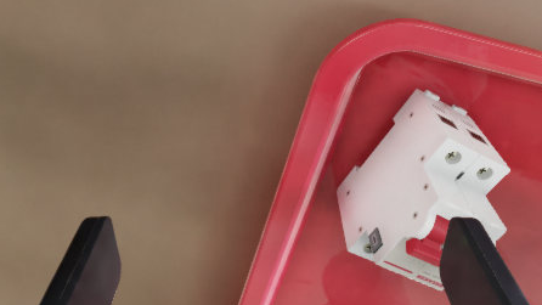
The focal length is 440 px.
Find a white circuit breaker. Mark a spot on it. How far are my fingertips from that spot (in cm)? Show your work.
Where the fingertips would meet: at (273, 209), depth ≈ 12.8 cm
White circuit breaker: at (397, 222), depth ≈ 18.9 cm
Forward = object depth − fingertip depth = 18.9 − 12.8 = 6.1 cm
Right of the fingertips ≈ 5.5 cm
Down from the fingertips ≈ 2.1 cm
Straight-line distance = √(forward² + right² + down²) = √(6.1² + 5.5² + 2.1²) = 8.5 cm
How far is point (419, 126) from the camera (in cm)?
20.6
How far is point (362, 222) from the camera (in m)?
0.215
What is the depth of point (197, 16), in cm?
21.0
